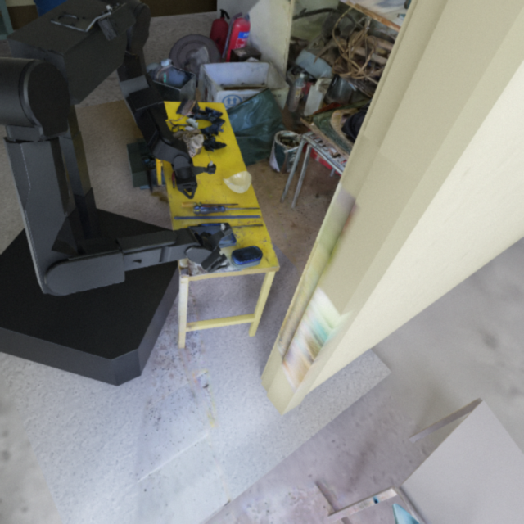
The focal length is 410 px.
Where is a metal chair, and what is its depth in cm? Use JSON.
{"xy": [304, 165], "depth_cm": 208.1}
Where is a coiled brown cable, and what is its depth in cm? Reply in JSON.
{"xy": [355, 43], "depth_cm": 247.0}
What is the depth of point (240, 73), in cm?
274.8
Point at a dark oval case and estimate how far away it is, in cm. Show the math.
Position in the image: (248, 259)
Opposite edges: (230, 260), (262, 253)
Span in the image = √((262 - 230)² + (260 - 253)²) = 33 px
Actual span ≈ 10.9 cm
Distance from the camera = focal length × actual span / span in the image = 410 × 10.9 / 33 = 135.4 cm
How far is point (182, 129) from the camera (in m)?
1.725
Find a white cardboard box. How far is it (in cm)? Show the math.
Position in the image: (248, 83)
Opposite edges: (198, 84), (289, 86)
Span in the image = √((289 - 198)² + (86 - 84)²) = 91 px
Actual span ≈ 58.7 cm
Distance from the camera = focal length × actual span / span in the image = 410 × 58.7 / 91 = 264.5 cm
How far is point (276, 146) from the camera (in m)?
2.369
